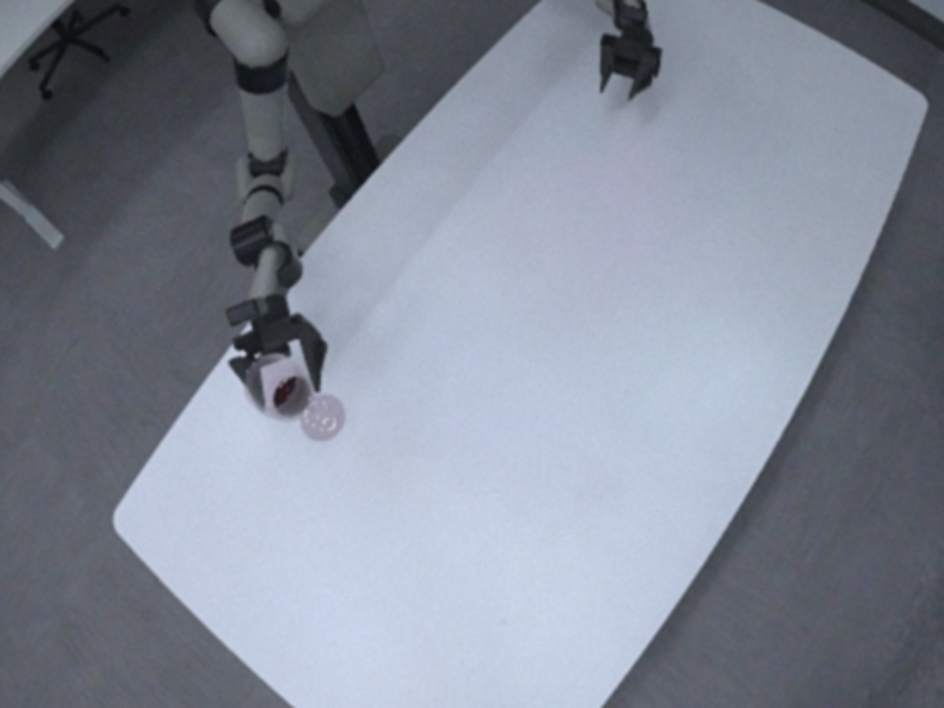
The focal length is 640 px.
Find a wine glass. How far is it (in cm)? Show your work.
Position in the image: (274, 396)
Edges: (275, 420), (310, 381)
Apparent size = √((310 - 275)² + (420 - 381)²) = 52 px
Real size ≈ 6.6 cm
Depth = focal length × real size / apparent size = 640 × 6.6 / 52 = 81.2 cm
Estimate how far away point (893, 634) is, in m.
1.421
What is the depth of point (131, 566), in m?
1.799
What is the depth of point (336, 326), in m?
1.025
